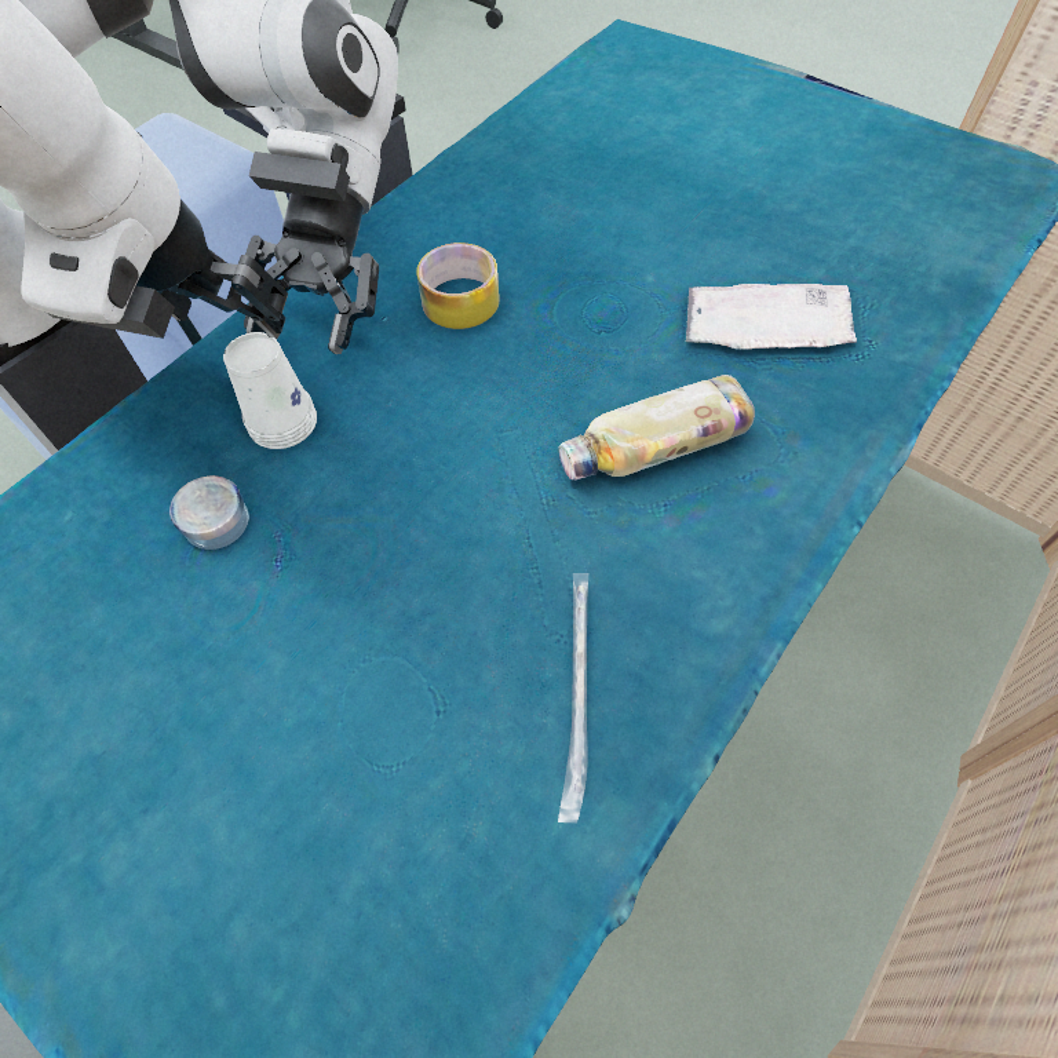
Question: which one is more distant the yellow tape roll at x=482, y=307 or the yellow drink bottle at x=657, y=420
Answer: The yellow tape roll.

Question: How long does the yellow drink bottle at x=657, y=420 measure from end to end?
Answer: About 15.9 cm.

Question: Jaw opening for the yellow tape roll at x=482, y=307?
Answer: About 8.6 cm.

